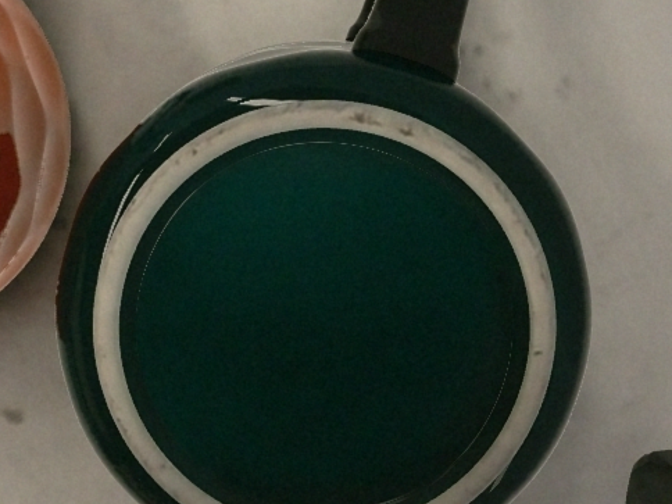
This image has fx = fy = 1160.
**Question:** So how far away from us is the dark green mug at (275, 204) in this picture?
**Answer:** 17.2 cm

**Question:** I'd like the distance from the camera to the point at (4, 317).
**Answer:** 25.9 cm

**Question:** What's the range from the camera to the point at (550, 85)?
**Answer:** 25.4 cm

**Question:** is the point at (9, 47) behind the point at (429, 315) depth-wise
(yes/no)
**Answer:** yes

